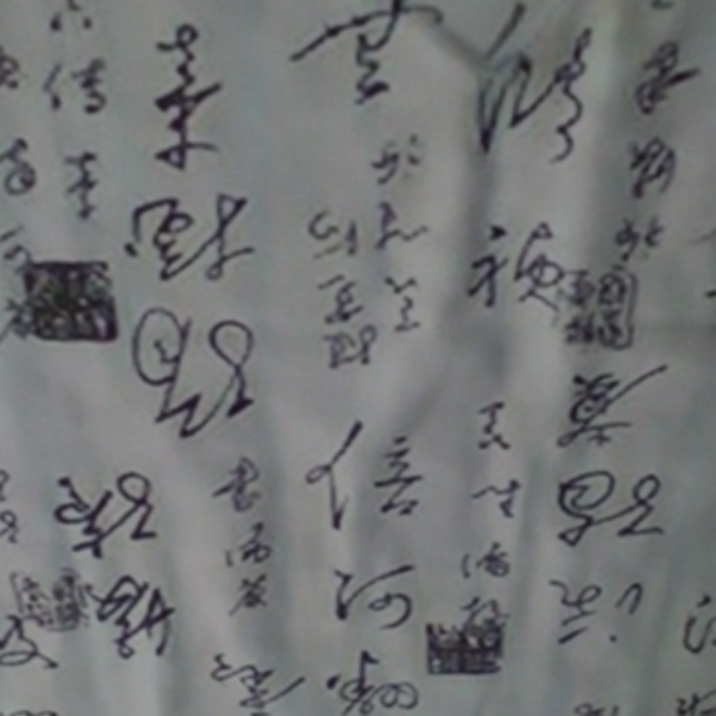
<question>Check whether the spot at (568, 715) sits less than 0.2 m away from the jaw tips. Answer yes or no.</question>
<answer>No</answer>
